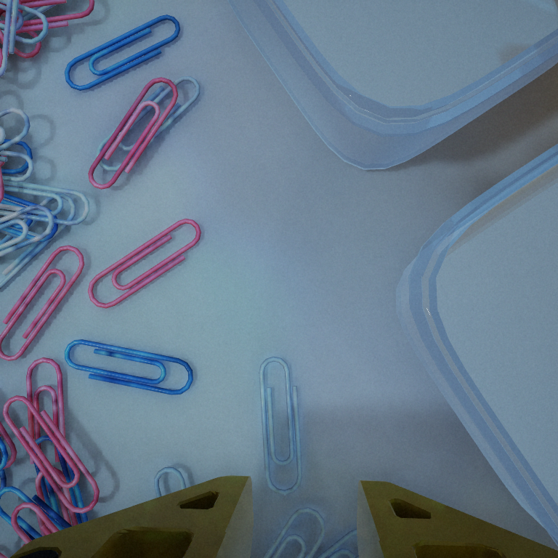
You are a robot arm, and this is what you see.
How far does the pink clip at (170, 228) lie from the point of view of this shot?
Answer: around 0.122 m
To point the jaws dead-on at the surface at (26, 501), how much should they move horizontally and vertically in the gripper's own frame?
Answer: 0.062 m left and 0.018 m down
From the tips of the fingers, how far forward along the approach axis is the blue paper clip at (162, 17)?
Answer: around 0.070 m
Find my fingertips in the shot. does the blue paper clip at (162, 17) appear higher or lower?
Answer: higher
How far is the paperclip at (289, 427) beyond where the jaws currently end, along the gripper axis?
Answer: around 0.025 m
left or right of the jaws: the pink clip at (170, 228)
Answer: left
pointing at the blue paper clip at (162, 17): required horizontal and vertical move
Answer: 0.037 m left and 0.083 m up
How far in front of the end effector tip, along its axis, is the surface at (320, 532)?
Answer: around 0.014 m
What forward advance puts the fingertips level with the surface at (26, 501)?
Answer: around 0.014 m
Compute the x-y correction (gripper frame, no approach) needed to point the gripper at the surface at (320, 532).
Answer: 0.004 m right and 0.024 m down
